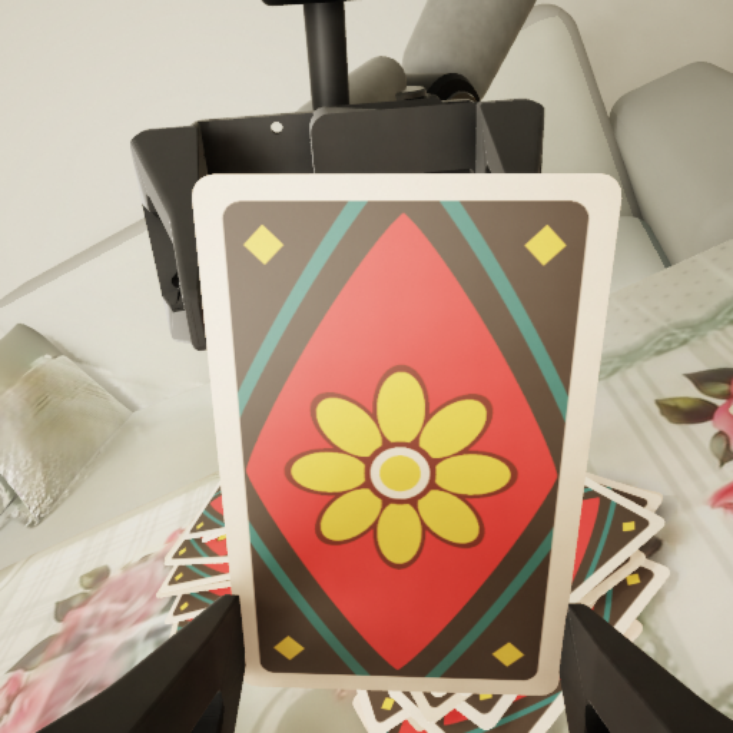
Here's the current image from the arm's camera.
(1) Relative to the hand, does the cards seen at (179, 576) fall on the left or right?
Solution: left
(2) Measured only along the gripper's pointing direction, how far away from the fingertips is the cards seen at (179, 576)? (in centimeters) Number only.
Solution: 18.4
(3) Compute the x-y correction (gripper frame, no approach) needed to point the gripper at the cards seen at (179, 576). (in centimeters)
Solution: 10.9 to the left and 14.3 down
